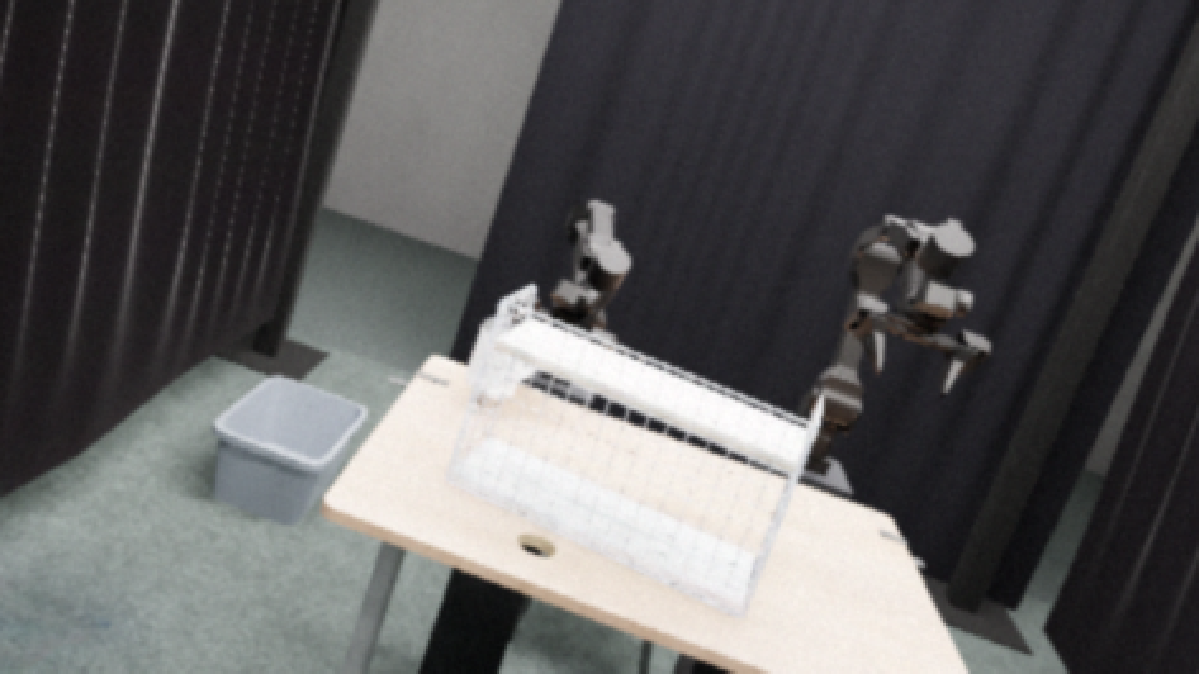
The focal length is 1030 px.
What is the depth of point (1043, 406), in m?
2.851
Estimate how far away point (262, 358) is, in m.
3.200
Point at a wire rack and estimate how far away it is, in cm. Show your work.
Pixel: (604, 373)
Edge pixels: (471, 391), (788, 510)
Size in the image = √((788 - 471)² + (510 - 391)²) = 339 px
Real size ≈ 42.0 cm
Depth = focal length × real size / size in the image = 1030 × 42.0 / 339 = 127.6 cm
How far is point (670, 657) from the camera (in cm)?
230.3
